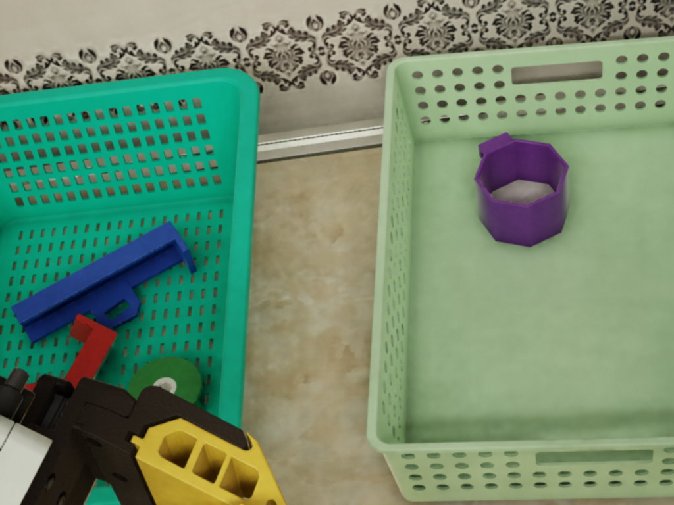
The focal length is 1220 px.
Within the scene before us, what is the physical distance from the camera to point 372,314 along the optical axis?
0.866 metres

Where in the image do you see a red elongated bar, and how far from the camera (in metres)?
[91,348], 0.843 metres

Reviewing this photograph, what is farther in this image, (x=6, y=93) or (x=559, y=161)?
(x=6, y=93)

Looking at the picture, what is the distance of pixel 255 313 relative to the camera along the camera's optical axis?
2.898 ft

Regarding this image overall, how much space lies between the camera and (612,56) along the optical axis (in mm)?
886

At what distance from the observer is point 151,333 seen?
34.95 inches

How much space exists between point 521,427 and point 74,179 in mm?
400

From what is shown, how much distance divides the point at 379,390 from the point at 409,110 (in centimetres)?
28.3

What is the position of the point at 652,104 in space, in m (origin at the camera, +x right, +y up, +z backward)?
(0.236, 0.111, -0.916)

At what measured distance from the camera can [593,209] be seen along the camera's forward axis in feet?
2.917

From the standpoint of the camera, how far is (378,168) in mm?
953

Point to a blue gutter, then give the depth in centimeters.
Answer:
(89, 285), 87.9 centimeters

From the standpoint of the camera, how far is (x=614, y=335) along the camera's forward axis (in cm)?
81.9

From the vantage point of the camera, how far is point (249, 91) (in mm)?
876

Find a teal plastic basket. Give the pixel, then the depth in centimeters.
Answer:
(227, 100), 89.9 centimeters

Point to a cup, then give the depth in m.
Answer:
[505, 185], 0.912 m

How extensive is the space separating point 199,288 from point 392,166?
0.174 meters

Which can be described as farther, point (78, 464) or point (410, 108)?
point (410, 108)

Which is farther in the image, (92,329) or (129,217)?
(129,217)

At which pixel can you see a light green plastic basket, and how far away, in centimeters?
[525, 376], 81.0 centimeters

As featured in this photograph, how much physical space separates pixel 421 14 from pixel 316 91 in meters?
0.111

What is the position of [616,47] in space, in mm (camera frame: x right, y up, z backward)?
(201, 148, -880)
